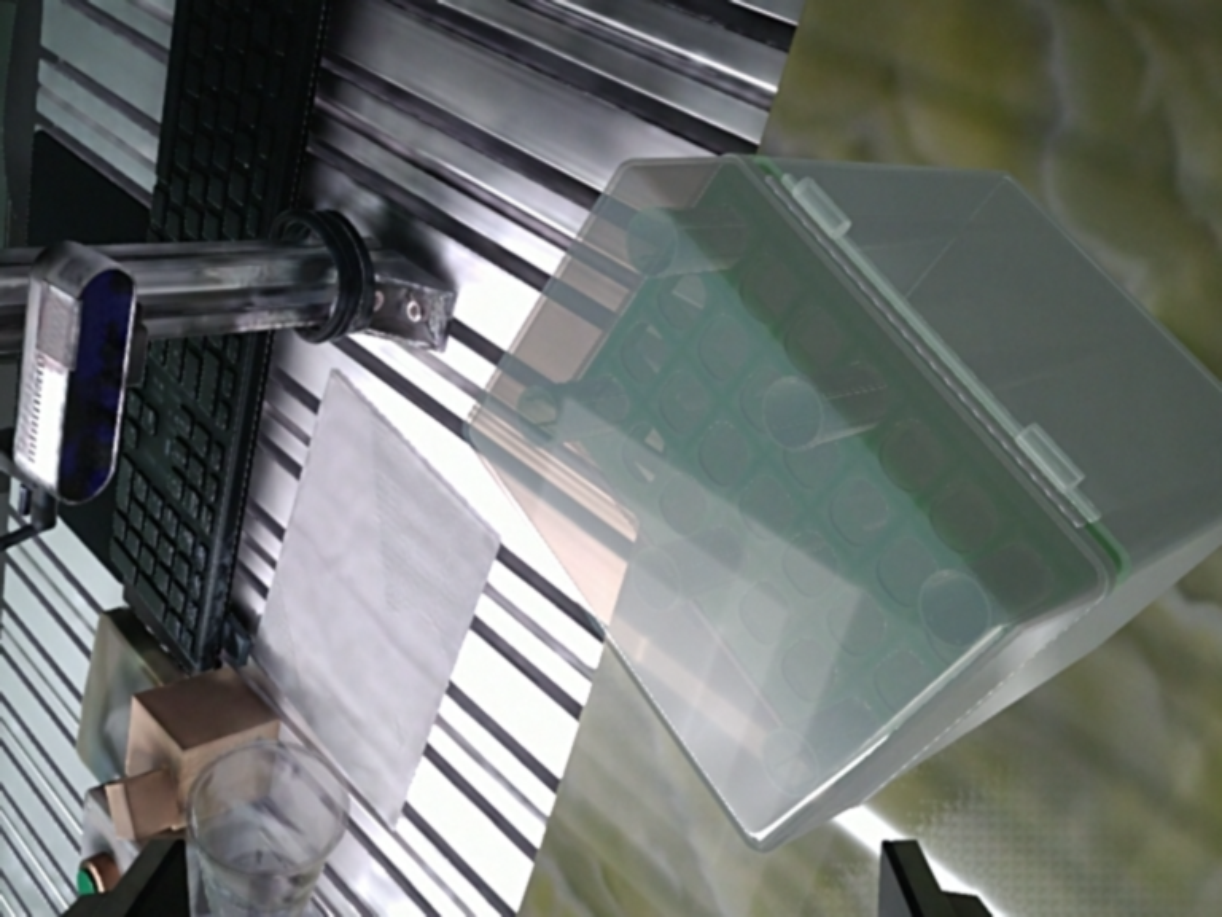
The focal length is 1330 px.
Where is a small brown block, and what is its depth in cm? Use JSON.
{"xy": [158, 809], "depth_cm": 68.2}
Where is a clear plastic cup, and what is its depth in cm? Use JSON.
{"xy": [284, 846], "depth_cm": 72.8}
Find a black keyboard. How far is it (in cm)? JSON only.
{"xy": [185, 588], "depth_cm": 72.7}
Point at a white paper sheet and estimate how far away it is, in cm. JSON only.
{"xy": [406, 588], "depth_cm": 62.0}
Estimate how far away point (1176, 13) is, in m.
0.35
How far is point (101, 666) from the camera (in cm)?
80.9
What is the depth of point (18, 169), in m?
1.46
